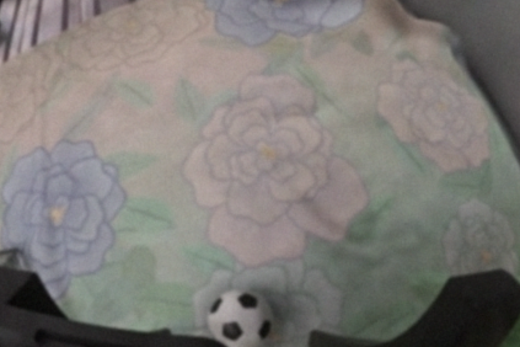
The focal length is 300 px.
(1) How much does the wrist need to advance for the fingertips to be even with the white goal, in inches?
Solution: The approach depth from the fingertips to the white goal is about 1.4 inches.
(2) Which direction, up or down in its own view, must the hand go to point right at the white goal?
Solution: In the wrist camera image, pointing straight at the white goal requires the gripper to move up.
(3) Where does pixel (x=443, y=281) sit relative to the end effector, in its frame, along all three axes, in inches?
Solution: The hand-frame displacement from the fingertips to pixel (x=443, y=281) is 5.7 inches right, 0.0 inches up and 1.3 inches forward.
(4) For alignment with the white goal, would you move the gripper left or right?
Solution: In this image, the white goal sits on the gripper's left.
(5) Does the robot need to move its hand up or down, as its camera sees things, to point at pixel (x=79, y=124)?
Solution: Going by the hand-eye camera, the hand must shift toward pixel (x=79, y=124) up.
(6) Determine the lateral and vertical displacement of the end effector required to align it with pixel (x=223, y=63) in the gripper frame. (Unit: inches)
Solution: To aim the arm at pixel (x=223, y=63), jog it 0.6 inches left and 5.4 inches up.
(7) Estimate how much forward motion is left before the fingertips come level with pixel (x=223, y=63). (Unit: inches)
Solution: Along the gripper's pointing direction, pixel (x=223, y=63) lies ahead of the fingertips by 5.8 inches.
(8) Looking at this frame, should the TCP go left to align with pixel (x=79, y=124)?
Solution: yes
